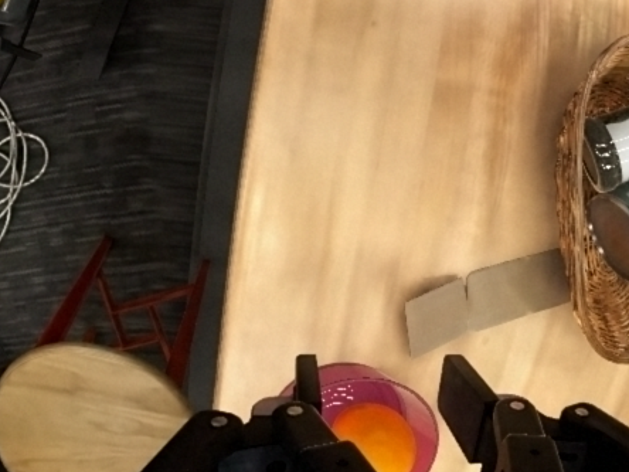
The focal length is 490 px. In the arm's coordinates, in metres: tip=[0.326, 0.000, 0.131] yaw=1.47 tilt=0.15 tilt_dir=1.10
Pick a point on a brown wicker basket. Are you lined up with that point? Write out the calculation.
Brown wicker basket: pixel (614, 70)
Spot straight below the gripper: (309, 267)
Gap right in the image ≈ 0.198 m
Gap up in the image ≈ 0.146 m
Image right, in the arm's axes = (cos(yaw), sin(yaw)) = (cos(1.47), sin(1.47)) = (0.101, 0.995)
Image up, in the arm's axes = (-sin(yaw), cos(yaw)) = (-0.995, 0.101)
Move = gap right × image right + gap up × image up = 0.198 × (0.101, 0.995) + 0.146 × (-0.995, 0.101) = (-0.125, 0.212) m
New position = tip + move = (0.326, 0.000) + (-0.125, 0.212) = (0.201, 0.212) m
Distance to move = √((-0.125)² + 0.212²) = 0.246 m
Lined up (within 0.02 m)? 0.246 ≥ 0.02, so no
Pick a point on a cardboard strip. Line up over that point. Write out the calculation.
Cardboard strip: pixel (507, 289)
Spot straight below the gripper: (309, 267)
Gap right in the image ≈ 0.142 m
Gap up in the image ≈ -0.017 m
Image right, in the arm's axes = (cos(yaw), sin(yaw)) = (cos(1.47), sin(1.47)) = (0.101, 0.995)
Image up, in the arm's axes = (-sin(yaw), cos(yaw)) = (-0.995, 0.101)
Move = gap right × image right + gap up × image up = 0.142 × (0.101, 0.995) + (-0.017) × (-0.995, 0.101) = (0.031, 0.140) m
New position = tip + move = (0.326, 0.000) + (0.031, 0.140) = (0.357, 0.140) m
Distance to move = √(0.031² + 0.140²) = 0.143 m
Lined up to begin with (within 0.02 m)? 0.143 ≥ 0.02, so no
